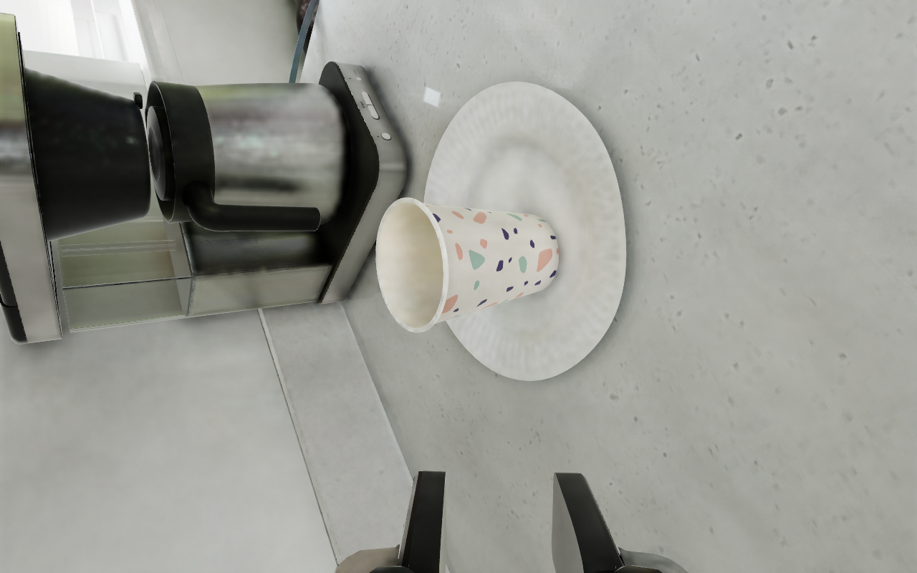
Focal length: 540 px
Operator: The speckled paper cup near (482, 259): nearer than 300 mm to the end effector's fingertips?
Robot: yes
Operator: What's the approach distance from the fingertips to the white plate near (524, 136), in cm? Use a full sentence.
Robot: Looking down the gripper's axis, the fingertips are behind the white plate near (524, 136) by 29.3 cm.
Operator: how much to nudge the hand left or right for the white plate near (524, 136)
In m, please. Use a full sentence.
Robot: To be in line with the white plate near (524, 136), the fingertips should slide 0.041 m to the right.
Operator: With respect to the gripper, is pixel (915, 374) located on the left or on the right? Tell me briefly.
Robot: To reach pixel (915, 374), the hand has to go right.
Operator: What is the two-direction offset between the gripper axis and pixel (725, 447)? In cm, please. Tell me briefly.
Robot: Move 14.4 cm to the right and 6.4 cm down.
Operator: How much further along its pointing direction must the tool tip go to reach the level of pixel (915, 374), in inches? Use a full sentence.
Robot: The along-axis distance from the fingertips to pixel (915, 374) works out to 4.2 in.
